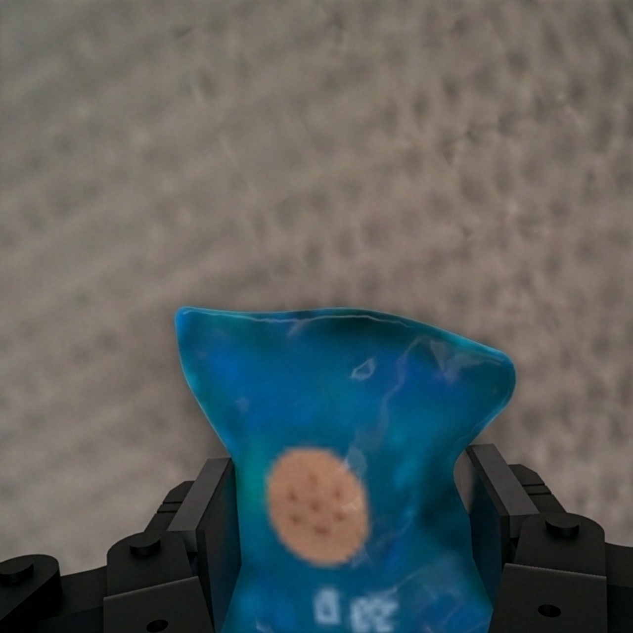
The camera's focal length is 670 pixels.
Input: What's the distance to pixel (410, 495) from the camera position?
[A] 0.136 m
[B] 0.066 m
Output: [A] 0.136 m
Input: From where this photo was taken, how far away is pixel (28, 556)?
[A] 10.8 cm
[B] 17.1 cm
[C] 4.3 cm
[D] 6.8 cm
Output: [A] 10.8 cm
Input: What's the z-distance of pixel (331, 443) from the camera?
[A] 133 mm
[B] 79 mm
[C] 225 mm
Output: [A] 133 mm
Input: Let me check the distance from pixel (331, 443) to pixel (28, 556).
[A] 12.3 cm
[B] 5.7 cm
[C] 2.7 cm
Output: [B] 5.7 cm
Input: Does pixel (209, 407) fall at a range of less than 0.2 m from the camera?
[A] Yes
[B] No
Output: [A] Yes
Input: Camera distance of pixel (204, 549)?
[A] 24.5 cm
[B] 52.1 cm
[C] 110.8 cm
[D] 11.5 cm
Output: [D] 11.5 cm
